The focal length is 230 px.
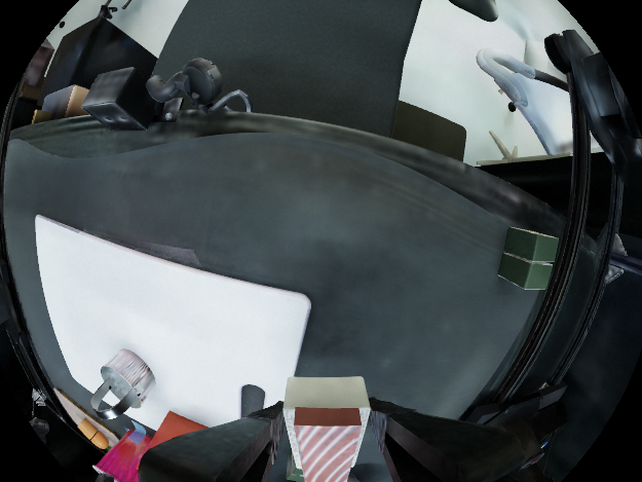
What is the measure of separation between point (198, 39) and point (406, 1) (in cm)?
37.0

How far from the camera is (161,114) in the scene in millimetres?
131

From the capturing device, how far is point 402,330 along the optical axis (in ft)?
0.553

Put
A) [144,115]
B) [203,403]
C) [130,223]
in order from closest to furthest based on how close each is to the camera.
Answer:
1. [144,115]
2. [130,223]
3. [203,403]

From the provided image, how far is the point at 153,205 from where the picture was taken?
0.471ft

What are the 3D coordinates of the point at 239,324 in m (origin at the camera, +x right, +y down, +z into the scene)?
(-0.059, 0.061, 0.158)

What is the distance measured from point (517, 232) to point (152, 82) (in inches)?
11.28

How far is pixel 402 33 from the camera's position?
262 mm

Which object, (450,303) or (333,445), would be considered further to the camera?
(450,303)

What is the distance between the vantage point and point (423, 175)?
0.143 meters

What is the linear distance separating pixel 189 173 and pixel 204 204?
0.025 meters

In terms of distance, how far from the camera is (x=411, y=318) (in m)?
0.167

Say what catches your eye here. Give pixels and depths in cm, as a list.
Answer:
- metal round cutter (134, 391): 13.4 cm
- toy salmon sushi (322, 452): 7.4 cm
- dark green block (536, 276): 12.6 cm

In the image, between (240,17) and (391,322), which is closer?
(391,322)

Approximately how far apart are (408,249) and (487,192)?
8.3 centimetres

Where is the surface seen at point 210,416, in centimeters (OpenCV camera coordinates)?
(-11.8, 18.8, 18.1)

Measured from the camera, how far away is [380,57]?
0.890 ft

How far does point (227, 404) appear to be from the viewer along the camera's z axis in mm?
176
